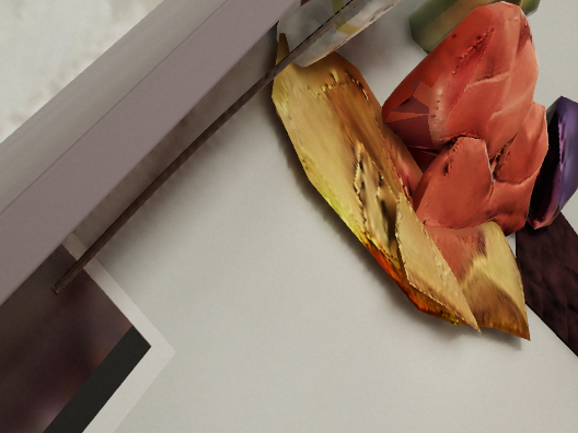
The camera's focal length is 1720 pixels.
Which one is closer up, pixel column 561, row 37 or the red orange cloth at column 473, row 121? The red orange cloth at column 473, row 121, it seems.
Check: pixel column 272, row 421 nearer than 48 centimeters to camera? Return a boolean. false
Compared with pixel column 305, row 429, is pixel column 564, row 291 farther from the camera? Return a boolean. true
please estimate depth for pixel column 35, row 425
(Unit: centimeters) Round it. 92 centimeters or so.
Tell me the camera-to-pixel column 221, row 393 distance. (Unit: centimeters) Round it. 104 centimeters, roughly.
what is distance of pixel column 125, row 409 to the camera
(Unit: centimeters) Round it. Estimated at 97 centimeters.
